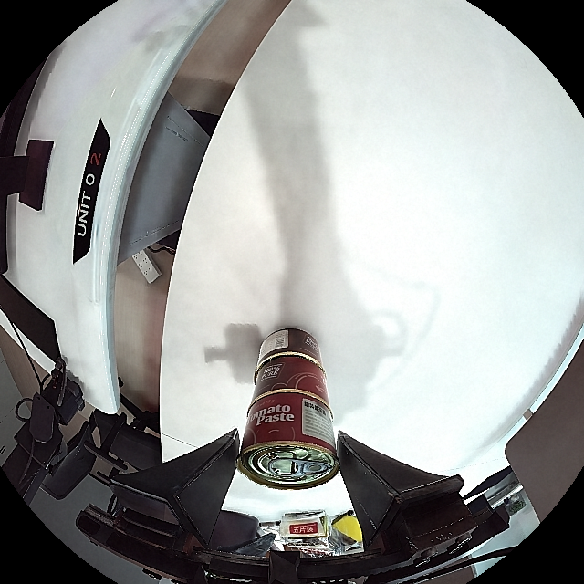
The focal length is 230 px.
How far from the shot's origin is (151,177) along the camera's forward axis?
0.377 m

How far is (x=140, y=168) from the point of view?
327 mm

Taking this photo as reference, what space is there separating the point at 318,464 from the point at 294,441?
0.027m

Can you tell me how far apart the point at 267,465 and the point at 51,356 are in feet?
1.232

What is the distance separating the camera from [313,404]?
11.7 centimetres

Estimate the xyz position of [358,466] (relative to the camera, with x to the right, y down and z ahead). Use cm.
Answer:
(2.9, 7.7, 8.0)

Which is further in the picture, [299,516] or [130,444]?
[130,444]

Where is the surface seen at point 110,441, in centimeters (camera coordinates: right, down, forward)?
(-87.3, 71.9, 72.3)

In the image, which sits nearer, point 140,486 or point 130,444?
point 140,486

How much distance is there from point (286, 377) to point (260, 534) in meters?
0.648

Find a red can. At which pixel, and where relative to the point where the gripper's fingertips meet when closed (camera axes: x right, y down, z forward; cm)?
(277, 452), offset (-0.5, -0.8, -2.7)

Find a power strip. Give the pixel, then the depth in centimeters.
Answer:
(151,266), 90.9 centimeters

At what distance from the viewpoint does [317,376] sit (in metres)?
0.146

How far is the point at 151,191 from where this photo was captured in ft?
1.328

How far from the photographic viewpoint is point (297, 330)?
0.188 metres

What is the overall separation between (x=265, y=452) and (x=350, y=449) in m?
0.041

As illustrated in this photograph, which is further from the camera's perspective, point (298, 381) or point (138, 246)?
point (138, 246)

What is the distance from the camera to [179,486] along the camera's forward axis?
2.12 inches

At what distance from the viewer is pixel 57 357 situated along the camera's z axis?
214 millimetres
